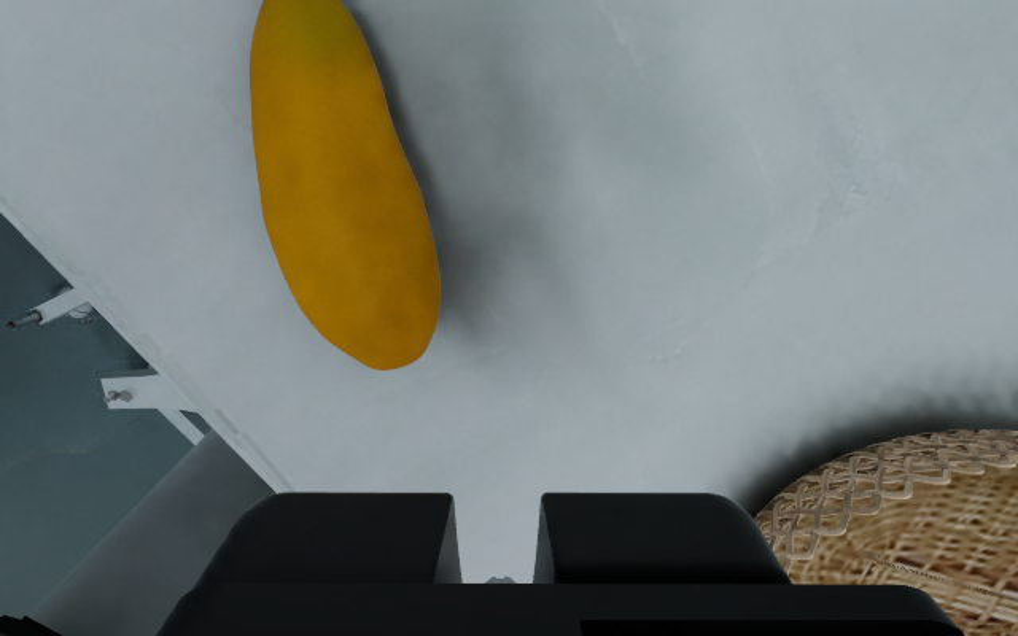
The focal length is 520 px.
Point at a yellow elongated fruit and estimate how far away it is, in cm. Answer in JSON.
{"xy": [336, 245], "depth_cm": 17.3}
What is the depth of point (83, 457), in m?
1.090
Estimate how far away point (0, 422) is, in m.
1.058
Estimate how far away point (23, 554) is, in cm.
115.5
